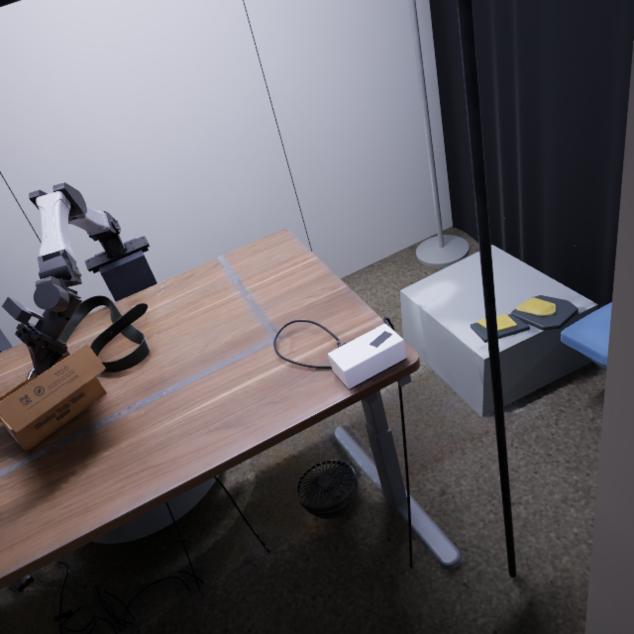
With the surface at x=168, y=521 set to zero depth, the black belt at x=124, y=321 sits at -1.6 feet.
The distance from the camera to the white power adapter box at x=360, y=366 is 3.9 feet.
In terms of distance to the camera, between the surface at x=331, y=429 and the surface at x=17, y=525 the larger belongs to the surface at x=331, y=429.
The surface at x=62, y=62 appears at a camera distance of 6.9 feet.
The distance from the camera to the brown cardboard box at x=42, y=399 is 3.8 feet.
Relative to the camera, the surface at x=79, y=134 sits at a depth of 7.3 feet.
